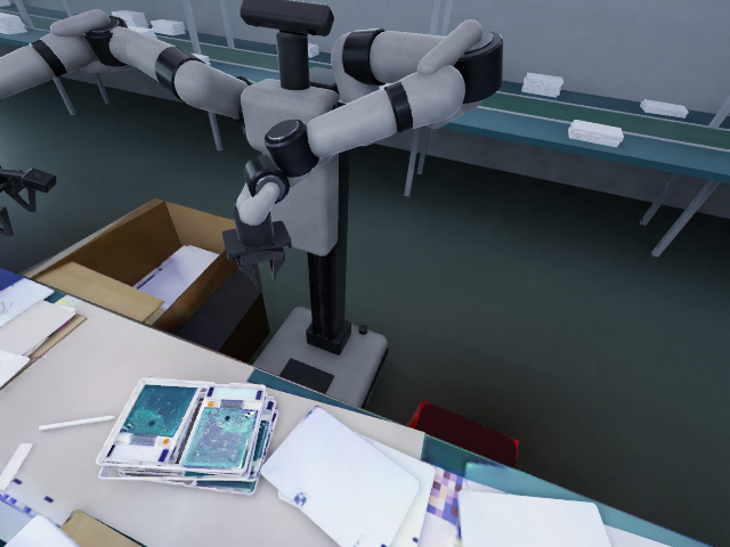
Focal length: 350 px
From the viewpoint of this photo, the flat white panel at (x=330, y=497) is 59.6 centimeters away.
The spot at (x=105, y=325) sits 86.0 centimeters from the camera.
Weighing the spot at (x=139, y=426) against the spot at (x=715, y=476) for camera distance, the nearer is the spot at (x=139, y=426).
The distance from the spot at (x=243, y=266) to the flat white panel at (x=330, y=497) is 41.7 centimeters.
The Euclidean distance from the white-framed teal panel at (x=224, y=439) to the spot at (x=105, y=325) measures 48.8 centimeters.
